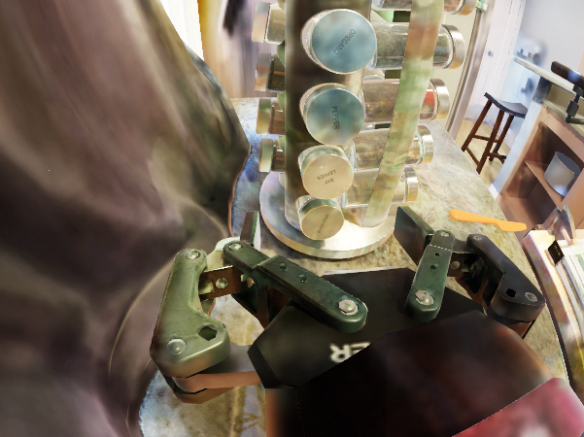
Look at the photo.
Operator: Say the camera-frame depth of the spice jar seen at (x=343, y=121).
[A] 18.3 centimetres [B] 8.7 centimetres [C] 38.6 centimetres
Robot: A
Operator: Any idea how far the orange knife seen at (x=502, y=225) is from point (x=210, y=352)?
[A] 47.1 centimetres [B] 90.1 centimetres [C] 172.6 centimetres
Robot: A
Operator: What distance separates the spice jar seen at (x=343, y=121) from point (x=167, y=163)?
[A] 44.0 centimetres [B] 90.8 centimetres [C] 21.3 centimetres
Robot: C
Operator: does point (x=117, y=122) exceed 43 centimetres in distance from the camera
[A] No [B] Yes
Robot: A
